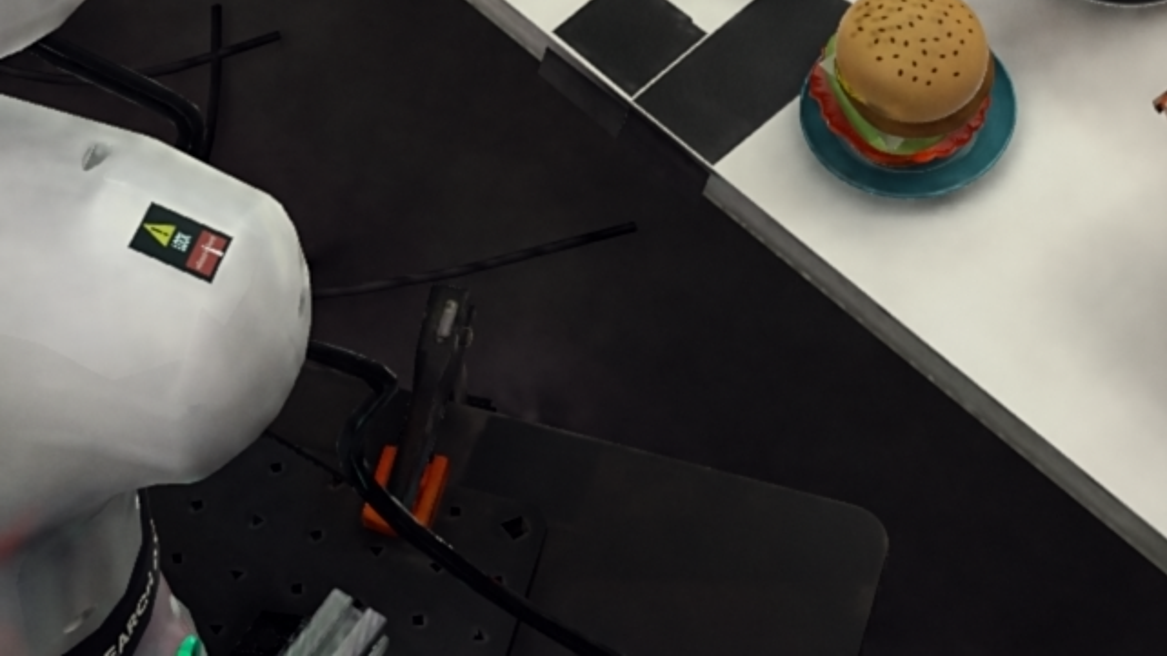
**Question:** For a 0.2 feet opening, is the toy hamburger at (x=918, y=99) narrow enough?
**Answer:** No.

